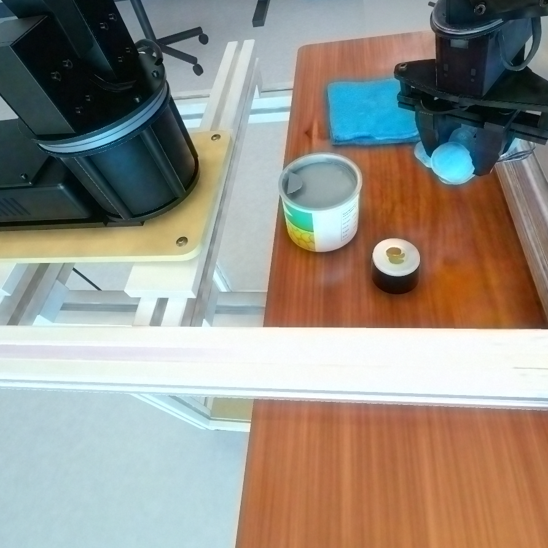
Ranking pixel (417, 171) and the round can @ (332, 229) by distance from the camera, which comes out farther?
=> Pixel (417, 171).
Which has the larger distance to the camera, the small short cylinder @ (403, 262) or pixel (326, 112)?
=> Pixel (326, 112).
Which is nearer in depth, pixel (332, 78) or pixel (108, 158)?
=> Pixel (108, 158).
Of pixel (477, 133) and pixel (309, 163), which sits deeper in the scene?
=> Pixel (309, 163).
